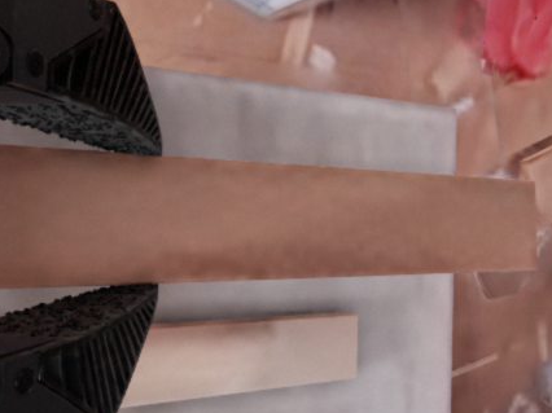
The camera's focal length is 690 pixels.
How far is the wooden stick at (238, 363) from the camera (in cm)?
25.8
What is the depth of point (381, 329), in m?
0.312
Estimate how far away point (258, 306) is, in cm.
27.9
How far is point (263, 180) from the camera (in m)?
0.211
